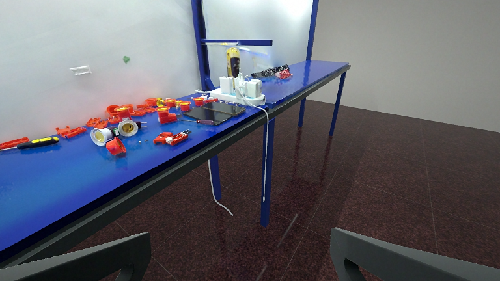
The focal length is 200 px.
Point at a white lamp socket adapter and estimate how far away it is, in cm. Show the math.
Location: (124, 127)
Endpoints: (118, 128), (141, 128)
Apparent size = 141 - 118 = 23 px
Actual size ~ 6.3 cm
Depth = focal length * actual size / apparent size = 200 * 6.3 / 23 = 54.8 cm
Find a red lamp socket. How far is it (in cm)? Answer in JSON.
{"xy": [166, 116], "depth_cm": 63.3}
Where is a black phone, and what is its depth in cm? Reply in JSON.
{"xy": [194, 113], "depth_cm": 69.5}
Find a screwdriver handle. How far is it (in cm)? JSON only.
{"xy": [38, 142], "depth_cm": 50.0}
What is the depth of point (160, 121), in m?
0.63
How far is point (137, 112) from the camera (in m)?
0.72
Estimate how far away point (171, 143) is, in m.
0.51
